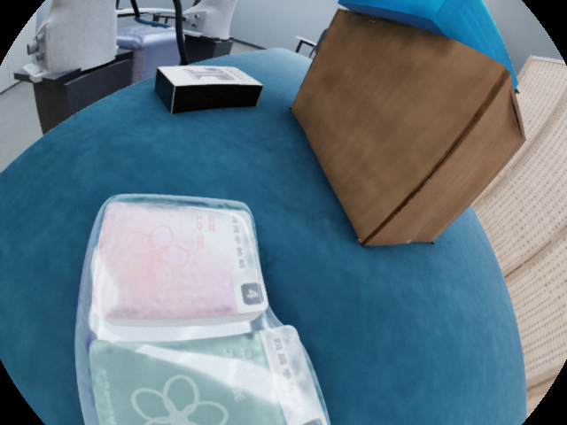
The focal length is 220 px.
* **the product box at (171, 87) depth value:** 16.3 centimetres.
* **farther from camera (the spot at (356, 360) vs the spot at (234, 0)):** The spot at (234, 0).
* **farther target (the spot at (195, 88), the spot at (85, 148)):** The spot at (195, 88).
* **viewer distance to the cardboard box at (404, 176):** 12.5 centimetres.
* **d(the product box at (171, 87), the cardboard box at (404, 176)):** 20.8 centimetres.
